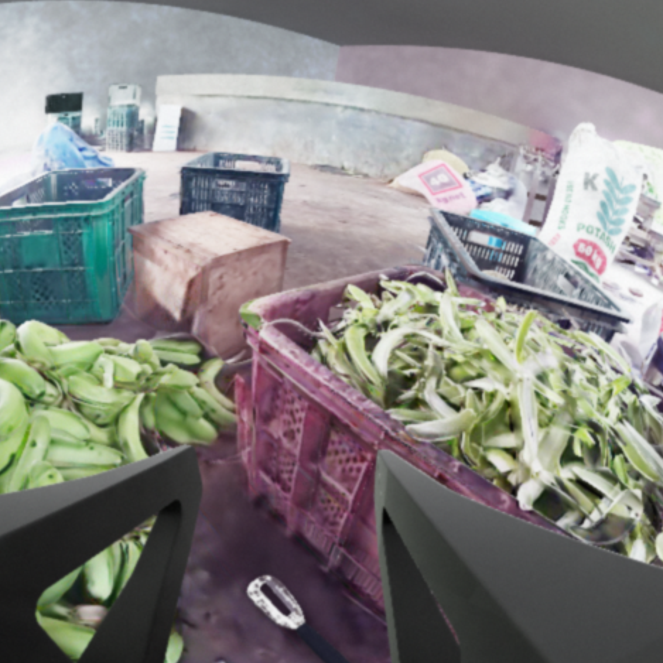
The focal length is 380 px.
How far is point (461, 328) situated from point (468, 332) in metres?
0.02

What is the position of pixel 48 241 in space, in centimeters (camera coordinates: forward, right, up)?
(64.8, -60.3, 19.4)

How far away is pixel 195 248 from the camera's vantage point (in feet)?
2.15

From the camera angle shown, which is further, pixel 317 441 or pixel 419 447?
pixel 317 441

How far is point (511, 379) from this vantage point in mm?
313

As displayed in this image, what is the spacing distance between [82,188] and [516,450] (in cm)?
133.2

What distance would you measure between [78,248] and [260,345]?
59.3cm

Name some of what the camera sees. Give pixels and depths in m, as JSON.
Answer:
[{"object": "empty green crate", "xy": [69, 259], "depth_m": 0.686}, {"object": "brown wooden box", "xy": [192, 293], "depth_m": 0.682}]

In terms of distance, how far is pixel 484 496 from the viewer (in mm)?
218

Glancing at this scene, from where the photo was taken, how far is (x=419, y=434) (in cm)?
25.3

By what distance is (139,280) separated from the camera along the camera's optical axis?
0.77 meters

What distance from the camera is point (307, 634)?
0.33 m

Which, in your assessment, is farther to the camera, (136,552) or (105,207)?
(105,207)

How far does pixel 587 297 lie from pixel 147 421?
88.8cm

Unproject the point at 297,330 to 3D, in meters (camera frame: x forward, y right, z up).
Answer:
(0.409, -0.036, 0.002)

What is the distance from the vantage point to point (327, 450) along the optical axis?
356 millimetres

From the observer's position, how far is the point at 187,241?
682 mm

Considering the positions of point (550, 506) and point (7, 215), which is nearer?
point (550, 506)
